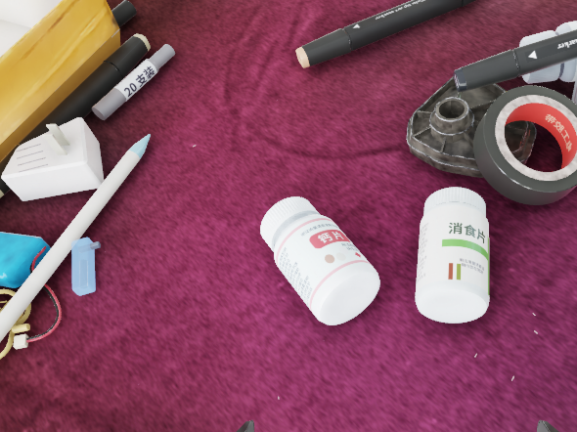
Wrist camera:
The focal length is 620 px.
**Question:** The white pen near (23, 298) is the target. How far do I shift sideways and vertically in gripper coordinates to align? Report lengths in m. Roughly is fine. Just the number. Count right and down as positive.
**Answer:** [-0.19, 0.03]

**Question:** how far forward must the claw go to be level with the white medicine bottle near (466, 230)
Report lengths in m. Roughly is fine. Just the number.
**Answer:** 0.13

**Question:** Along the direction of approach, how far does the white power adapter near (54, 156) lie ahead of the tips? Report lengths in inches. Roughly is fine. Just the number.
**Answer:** 9

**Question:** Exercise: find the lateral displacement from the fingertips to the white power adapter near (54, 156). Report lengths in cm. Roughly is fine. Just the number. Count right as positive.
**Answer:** -19

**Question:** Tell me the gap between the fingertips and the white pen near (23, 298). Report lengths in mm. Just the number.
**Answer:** 248

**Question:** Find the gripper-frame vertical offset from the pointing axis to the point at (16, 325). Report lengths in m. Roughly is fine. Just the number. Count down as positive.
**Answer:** 0.05

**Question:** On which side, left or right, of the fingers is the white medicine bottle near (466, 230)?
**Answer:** right

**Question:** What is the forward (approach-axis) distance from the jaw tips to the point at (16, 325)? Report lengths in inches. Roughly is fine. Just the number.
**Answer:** 6

